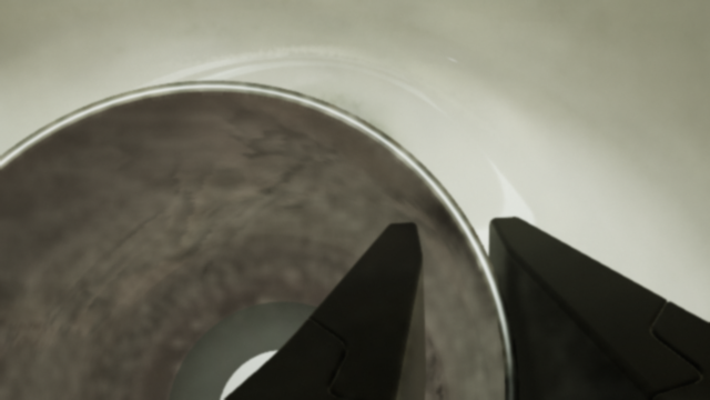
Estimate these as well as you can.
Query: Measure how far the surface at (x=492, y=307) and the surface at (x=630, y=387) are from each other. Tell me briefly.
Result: Around 1.2 inches.
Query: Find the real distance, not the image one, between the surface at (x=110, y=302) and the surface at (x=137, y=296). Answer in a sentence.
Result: It's about 0.4 inches.
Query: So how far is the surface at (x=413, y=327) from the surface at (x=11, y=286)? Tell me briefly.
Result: Around 2.8 inches.
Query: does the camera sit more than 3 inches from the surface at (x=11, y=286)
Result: Yep.
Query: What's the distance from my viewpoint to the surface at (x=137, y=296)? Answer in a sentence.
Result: The camera is 6.6 inches from the surface at (x=137, y=296).
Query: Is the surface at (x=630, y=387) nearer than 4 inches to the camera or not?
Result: Yep.
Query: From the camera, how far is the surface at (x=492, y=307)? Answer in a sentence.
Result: The depth is 3.6 inches.
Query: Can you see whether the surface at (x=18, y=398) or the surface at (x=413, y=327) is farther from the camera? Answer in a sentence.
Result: The surface at (x=18, y=398) sits farther back.
